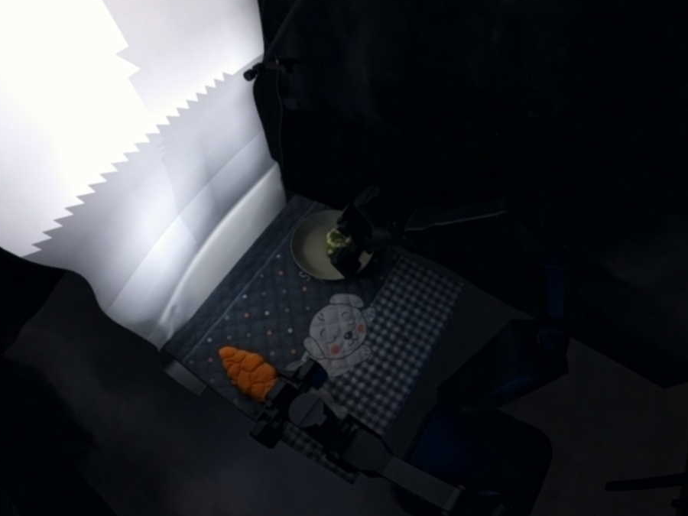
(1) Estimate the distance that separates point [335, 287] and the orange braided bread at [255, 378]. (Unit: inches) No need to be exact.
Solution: 11
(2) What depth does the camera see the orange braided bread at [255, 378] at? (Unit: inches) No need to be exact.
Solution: 28
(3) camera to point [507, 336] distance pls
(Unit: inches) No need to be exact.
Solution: 33
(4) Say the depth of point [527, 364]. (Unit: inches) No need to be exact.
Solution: 30
